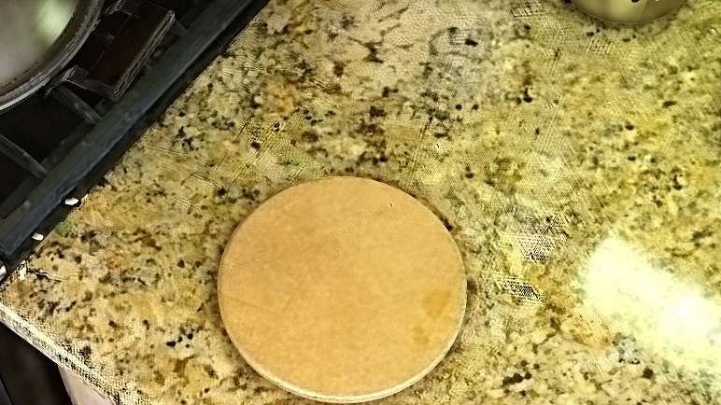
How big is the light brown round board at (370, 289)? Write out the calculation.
Actual span ≈ 18.0 cm
Opposite edges: (217, 289), (466, 289)
Span in pixels = 466 − 217 = 249 px
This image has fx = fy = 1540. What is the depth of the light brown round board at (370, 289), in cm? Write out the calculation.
Distance from the camera = focal length × actual span / span in pixels = 1540 × 18.0 / 249 = 111.3 cm
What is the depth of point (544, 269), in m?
1.135
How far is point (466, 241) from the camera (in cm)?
114.3
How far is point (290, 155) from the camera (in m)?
1.169
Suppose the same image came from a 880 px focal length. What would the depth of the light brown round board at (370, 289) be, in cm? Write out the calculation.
Distance from the camera = focal length × actual span / span in pixels = 880 × 18.0 / 249 = 63.6 cm
